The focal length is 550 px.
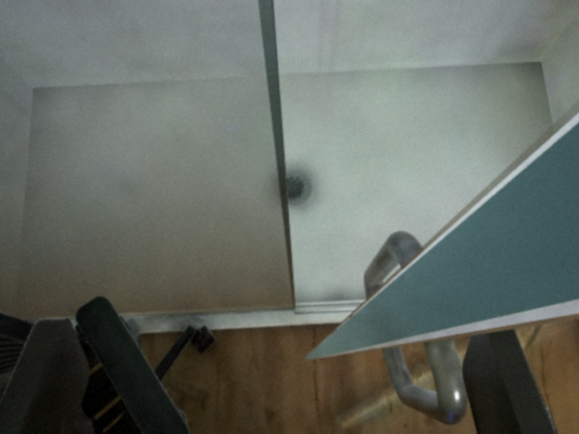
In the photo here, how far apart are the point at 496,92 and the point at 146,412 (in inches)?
53.58

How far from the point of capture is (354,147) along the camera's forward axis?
62.80 inches

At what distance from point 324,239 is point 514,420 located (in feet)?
4.694

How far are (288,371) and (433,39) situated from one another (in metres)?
0.986

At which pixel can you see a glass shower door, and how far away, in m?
(532, 259), 0.033 m

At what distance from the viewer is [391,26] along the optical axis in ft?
4.747

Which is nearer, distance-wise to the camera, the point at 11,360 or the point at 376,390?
the point at 11,360

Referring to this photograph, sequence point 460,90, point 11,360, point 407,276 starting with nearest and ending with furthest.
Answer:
point 407,276 < point 11,360 < point 460,90

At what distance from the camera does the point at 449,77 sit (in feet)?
5.402

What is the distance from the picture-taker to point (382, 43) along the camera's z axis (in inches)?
60.04

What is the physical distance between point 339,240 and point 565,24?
2.764ft

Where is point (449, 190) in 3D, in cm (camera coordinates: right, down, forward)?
(45.4, -7.6, 155.7)

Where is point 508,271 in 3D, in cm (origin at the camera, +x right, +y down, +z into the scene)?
(1.5, 0.4, 3.7)

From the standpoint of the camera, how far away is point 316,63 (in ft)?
5.277

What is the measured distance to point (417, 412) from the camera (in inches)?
55.51

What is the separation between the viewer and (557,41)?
1552 millimetres

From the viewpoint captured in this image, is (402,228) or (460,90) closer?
(402,228)

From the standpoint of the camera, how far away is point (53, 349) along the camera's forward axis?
110 millimetres
